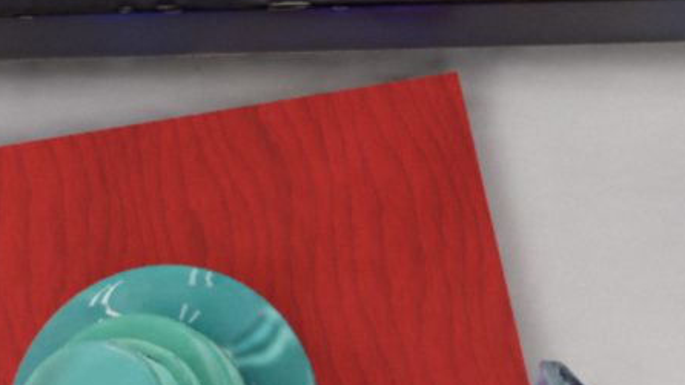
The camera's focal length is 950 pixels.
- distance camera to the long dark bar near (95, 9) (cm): 21
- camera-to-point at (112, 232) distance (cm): 22
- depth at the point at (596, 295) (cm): 23
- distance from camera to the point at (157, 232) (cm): 22
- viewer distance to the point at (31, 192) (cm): 22
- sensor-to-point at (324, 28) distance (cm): 23
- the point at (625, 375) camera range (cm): 22
